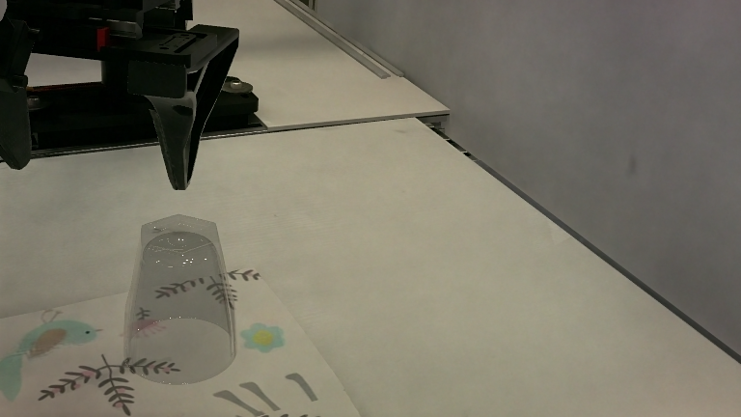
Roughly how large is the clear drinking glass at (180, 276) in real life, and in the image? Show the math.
Physical span ≈ 9.0 cm
Edge pixels: (180, 214), (180, 385)
Span in the image = 385 - 214 = 171 px
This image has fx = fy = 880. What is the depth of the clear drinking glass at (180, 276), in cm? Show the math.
Distance = focal length × physical span / span in the image = 880 × 9.0 / 171 = 46.3 cm
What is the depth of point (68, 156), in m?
0.69
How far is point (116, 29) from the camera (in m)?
0.32
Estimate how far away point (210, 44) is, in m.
0.34
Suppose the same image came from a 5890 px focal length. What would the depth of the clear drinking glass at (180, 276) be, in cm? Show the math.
Distance = focal length × physical span / span in the image = 5890 × 9.0 / 171 = 310.0 cm
